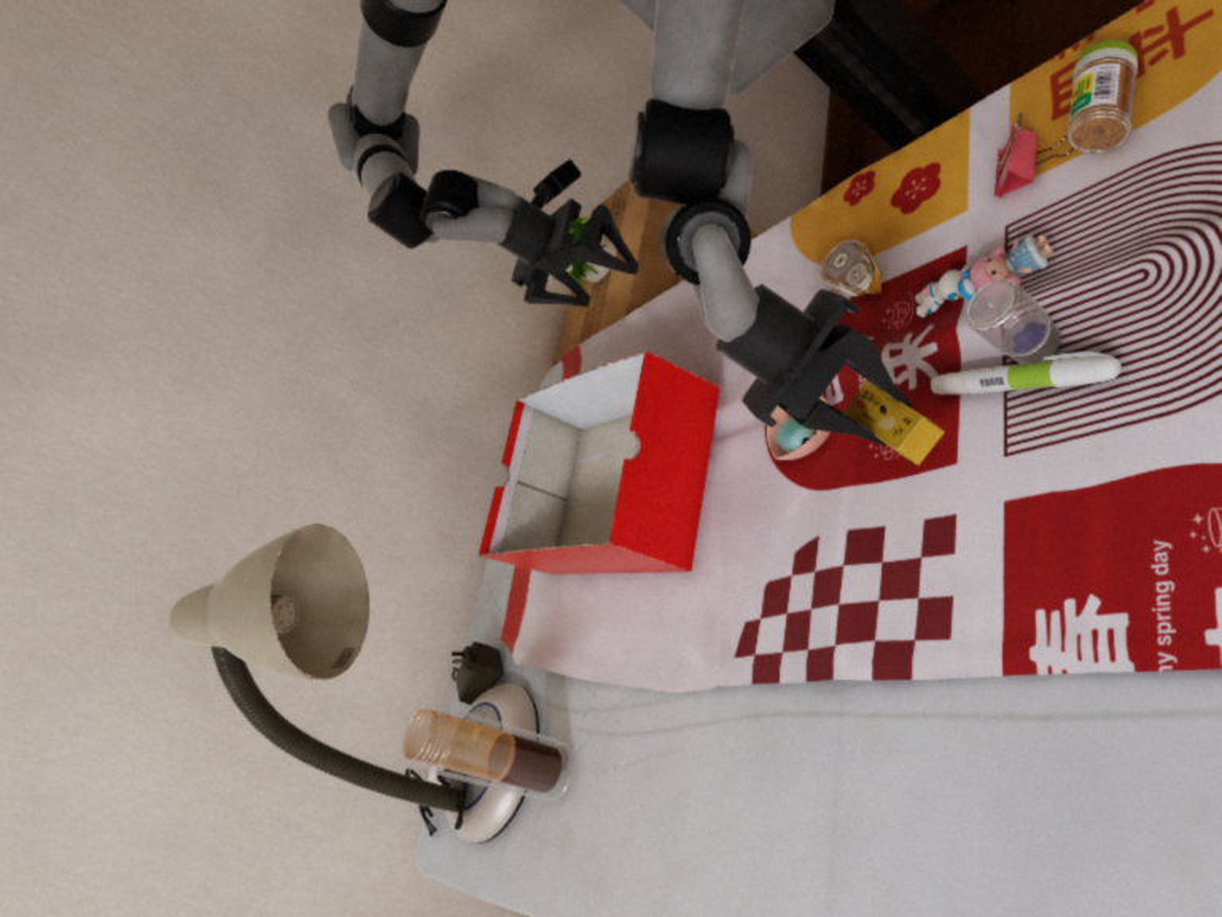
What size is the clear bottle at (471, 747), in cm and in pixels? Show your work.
Real size: about 17.2 cm
Opposite edges: (405, 731), (574, 774)
Size in the image = sqrt((574 - 405)^2 + (774 - 731)^2) = 174 px
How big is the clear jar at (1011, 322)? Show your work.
Real size: about 5.9 cm
Opposite edges: (978, 291), (1040, 348)
Size in the image = sqrt((1040 - 978)^2 + (348 - 291)^2) = 84 px
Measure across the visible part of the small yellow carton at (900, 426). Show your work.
Real size: about 7.2 cm
Opposite edges: (856, 394), (930, 448)
Size in the image = sqrt((930 - 856)^2 + (448 - 394)^2) = 92 px
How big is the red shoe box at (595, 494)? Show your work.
Real size: about 23.2 cm
Opposite edges: (583, 572), (616, 361)
Size in the image = sqrt((616 - 583)^2 + (572 - 361)^2) = 214 px
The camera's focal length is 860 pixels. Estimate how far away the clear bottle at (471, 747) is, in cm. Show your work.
Depth = focal length * real size / size in the image = 860 * 17.2 / 174 = 85.0 cm
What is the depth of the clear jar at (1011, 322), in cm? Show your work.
Depth = focal length * real size / size in the image = 860 * 5.9 / 84 = 60.4 cm
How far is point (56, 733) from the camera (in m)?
0.91
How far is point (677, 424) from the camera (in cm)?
86.0
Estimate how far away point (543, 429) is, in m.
1.07
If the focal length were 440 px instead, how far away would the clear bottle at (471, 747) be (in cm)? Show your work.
Depth = focal length * real size / size in the image = 440 * 17.2 / 174 = 43.5 cm
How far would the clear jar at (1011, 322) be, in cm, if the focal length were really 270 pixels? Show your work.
Depth = focal length * real size / size in the image = 270 * 5.9 / 84 = 19.0 cm
